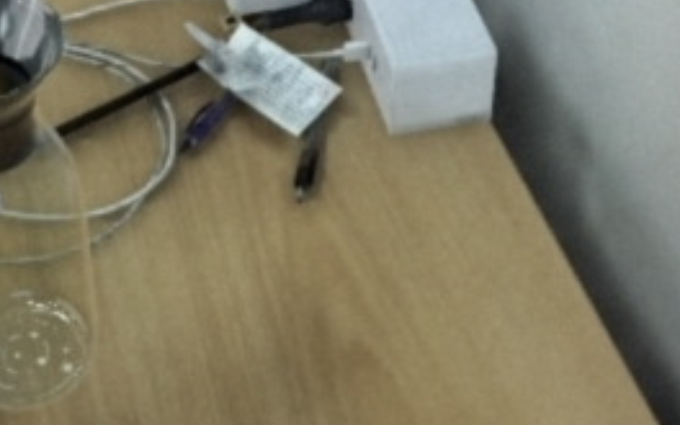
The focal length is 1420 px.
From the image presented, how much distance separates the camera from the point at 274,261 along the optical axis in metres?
0.906

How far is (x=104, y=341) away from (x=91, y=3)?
0.312 m

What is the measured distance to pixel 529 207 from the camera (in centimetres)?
95.0

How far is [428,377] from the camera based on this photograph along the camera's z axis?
85.5 centimetres

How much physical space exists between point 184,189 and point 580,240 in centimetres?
36.5

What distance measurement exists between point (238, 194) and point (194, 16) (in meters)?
0.180

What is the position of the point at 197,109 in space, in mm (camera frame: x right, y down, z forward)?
(-100, -72, 992)

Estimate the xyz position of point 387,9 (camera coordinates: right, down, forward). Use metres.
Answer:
(0.033, -0.141, 0.987)

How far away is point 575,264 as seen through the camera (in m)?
1.169

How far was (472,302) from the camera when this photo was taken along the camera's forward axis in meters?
0.894

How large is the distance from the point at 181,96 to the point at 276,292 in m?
0.186

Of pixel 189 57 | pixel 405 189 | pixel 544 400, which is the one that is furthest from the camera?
pixel 189 57

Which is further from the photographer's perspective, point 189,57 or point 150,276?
point 189,57

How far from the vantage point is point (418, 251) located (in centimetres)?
91.9

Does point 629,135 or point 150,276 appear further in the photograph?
point 629,135

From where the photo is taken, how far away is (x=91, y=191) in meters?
0.935

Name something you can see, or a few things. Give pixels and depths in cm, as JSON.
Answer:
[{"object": "black cable", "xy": [96, 112], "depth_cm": 96.2}, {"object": "white box", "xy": [408, 21], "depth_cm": 97.9}]

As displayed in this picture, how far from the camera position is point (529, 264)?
3.011 ft
